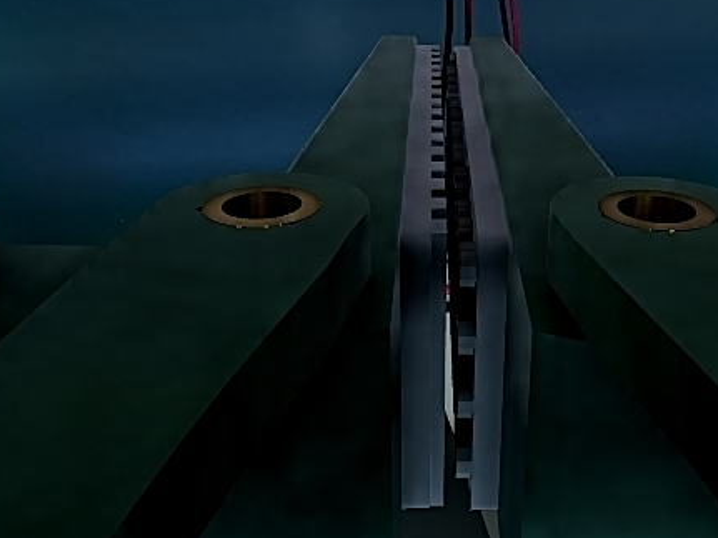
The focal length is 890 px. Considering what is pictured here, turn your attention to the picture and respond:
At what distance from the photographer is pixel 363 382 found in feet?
0.145

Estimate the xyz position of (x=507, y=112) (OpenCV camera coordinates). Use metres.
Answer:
(0.014, -0.014, 0.080)

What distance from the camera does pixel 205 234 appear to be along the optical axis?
0.141 ft

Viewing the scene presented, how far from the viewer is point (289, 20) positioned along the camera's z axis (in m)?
0.204

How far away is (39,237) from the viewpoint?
0.282 m

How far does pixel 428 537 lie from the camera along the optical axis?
1.651 feet

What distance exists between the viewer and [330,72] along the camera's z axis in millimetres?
216

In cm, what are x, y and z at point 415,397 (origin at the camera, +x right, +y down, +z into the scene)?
(0.4, 0.9, 6.1)

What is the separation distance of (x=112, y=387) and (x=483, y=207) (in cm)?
3.5

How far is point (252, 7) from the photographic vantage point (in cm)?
20.2

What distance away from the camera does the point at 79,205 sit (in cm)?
26.8

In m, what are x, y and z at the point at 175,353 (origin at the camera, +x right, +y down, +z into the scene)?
(-0.006, 0.003, 0.033)

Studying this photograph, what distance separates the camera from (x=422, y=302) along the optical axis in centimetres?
5.8
